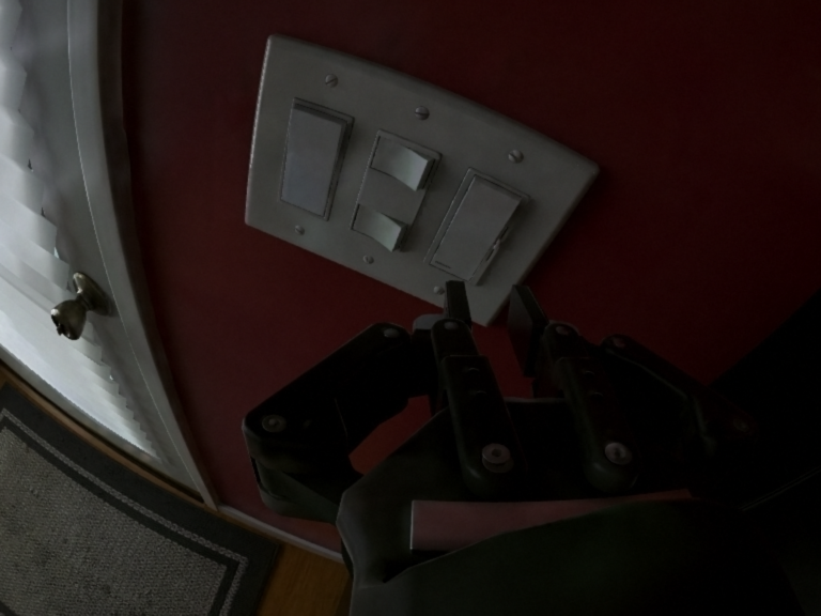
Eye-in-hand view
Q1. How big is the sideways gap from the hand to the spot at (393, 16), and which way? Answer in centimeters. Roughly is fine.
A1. Left by 4 centimeters.

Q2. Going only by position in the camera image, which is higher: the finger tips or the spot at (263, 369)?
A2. The finger tips.

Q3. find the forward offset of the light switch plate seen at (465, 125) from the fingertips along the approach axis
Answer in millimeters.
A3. About 37 millimeters.

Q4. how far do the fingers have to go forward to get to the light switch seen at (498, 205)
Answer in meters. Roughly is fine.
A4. About 0.04 meters.

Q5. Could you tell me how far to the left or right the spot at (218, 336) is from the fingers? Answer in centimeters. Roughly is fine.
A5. Left by 22 centimeters.

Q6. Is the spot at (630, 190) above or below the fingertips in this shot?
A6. Above.

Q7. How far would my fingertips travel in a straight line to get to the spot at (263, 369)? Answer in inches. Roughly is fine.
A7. About 11 inches.

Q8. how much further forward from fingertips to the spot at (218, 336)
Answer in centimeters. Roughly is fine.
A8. About 15 centimeters.

